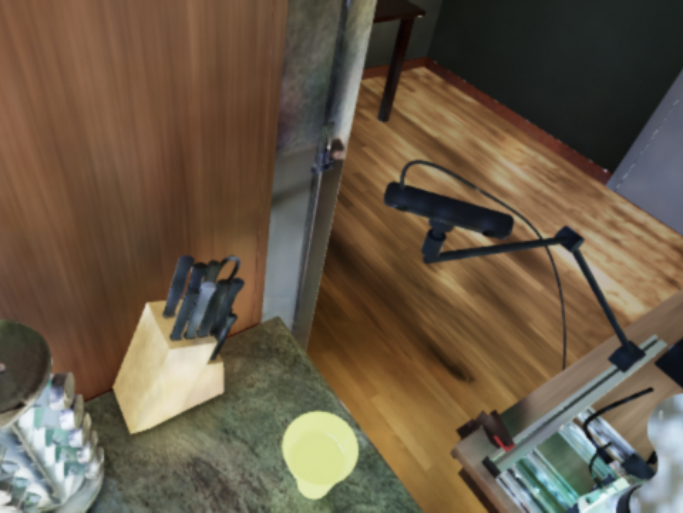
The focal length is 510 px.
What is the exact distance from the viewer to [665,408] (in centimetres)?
76.0

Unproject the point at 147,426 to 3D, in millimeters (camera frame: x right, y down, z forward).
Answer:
(-347, 303, 888)

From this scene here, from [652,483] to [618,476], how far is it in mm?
219

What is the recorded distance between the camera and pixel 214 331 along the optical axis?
836 mm

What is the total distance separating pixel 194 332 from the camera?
80.4 cm

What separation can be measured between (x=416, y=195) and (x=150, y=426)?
0.624m

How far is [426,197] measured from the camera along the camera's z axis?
68.5 cm

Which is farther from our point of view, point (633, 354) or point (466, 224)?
point (633, 354)

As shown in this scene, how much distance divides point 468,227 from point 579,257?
21.98 inches

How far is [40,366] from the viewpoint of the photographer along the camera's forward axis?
1.960 ft

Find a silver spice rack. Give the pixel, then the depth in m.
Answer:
(4, 374), 0.579 m

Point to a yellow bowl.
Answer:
(306,439)

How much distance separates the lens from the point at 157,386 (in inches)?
32.23

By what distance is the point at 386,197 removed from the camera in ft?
2.260

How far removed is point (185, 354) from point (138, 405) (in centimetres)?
14.2

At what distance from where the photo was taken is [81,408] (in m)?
0.676

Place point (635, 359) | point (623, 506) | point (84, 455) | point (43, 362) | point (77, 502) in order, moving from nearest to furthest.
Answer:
point (43, 362)
point (84, 455)
point (77, 502)
point (623, 506)
point (635, 359)

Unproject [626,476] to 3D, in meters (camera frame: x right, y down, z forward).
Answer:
(0.557, 0.430, 1.024)

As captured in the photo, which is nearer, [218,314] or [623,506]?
[218,314]

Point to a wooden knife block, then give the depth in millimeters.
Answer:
[144, 376], 832 millimeters
